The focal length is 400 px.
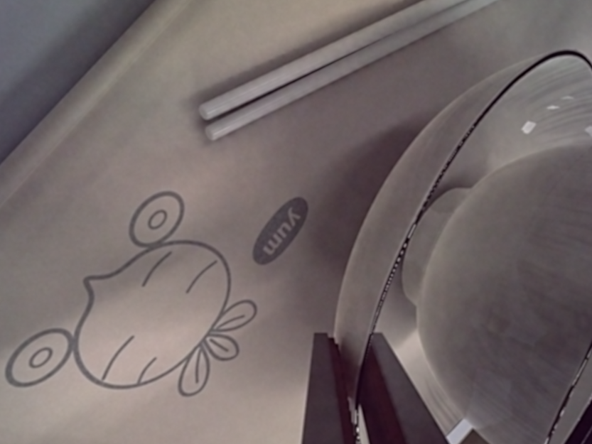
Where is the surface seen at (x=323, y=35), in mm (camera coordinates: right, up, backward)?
(9, 62, -136)

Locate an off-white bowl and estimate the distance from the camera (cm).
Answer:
[507,253], 10.8 cm

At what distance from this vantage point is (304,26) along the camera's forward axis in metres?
0.130

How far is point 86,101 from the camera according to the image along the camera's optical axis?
0.287 ft

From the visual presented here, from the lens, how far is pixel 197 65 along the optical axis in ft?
0.369

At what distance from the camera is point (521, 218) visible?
0.110m

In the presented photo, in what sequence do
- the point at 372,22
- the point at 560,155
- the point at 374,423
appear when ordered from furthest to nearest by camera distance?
the point at 372,22 > the point at 560,155 > the point at 374,423

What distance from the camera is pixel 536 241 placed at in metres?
0.104

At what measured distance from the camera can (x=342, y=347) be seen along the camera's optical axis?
0.399 ft

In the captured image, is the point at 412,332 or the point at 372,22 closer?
the point at 372,22

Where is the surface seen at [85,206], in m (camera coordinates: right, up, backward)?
(-0.055, 0.004, -0.107)

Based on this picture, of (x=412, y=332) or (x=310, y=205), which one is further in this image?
(x=412, y=332)

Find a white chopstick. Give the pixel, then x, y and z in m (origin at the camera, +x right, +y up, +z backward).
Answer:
(283, 99), at (-0.004, 0.038, -0.126)

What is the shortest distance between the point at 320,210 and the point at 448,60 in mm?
93

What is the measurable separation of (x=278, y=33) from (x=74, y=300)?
99mm

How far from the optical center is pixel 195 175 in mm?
124

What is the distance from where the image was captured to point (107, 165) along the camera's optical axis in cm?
10.7

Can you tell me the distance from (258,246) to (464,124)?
81mm
